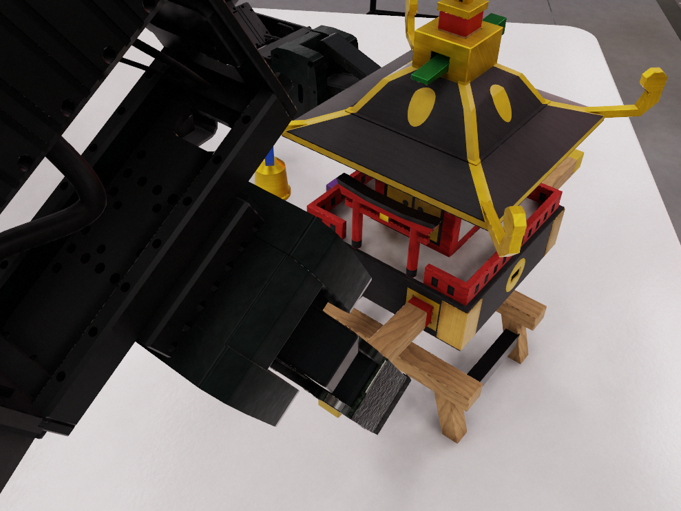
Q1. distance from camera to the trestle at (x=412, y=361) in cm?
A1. About 43.0 cm

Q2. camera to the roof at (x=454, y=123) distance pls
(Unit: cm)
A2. About 34.0 cm

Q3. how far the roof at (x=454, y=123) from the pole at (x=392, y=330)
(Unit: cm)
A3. About 11.0 cm

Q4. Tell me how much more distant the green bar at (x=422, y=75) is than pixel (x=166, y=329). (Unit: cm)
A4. About 16.3 cm

